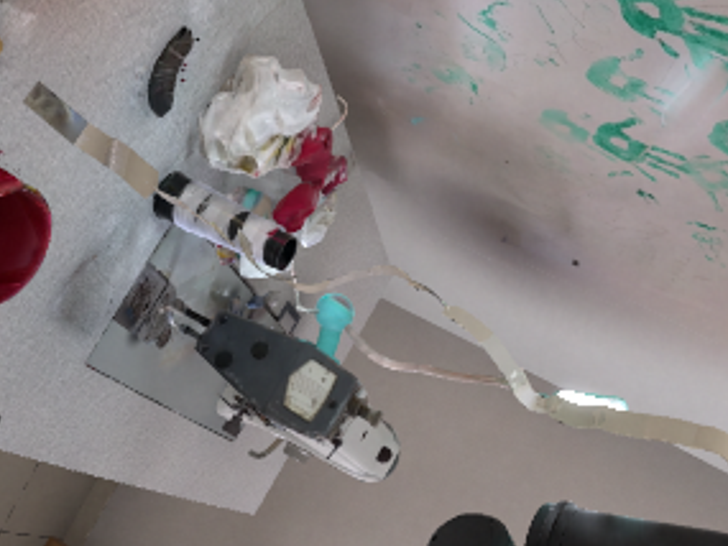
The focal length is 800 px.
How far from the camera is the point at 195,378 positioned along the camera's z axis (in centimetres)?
95.8

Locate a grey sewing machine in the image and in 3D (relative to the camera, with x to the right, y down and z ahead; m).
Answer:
[315,394], at (-0.045, 0.111, 0.732)

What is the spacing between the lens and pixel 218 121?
2.352 feet

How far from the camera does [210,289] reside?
2.938ft

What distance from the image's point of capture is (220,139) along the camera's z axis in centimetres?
72.0

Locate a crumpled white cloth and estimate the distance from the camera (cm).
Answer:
(246,139), 71.4 cm

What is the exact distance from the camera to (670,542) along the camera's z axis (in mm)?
600

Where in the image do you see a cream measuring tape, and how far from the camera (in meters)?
(517, 383), 0.349 meters

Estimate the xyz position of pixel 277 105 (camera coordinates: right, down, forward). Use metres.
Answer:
(-0.077, -0.150, 0.705)

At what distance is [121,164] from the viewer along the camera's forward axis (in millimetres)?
408

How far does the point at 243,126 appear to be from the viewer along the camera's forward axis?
71.2 centimetres

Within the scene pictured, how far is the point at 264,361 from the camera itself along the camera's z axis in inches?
29.58
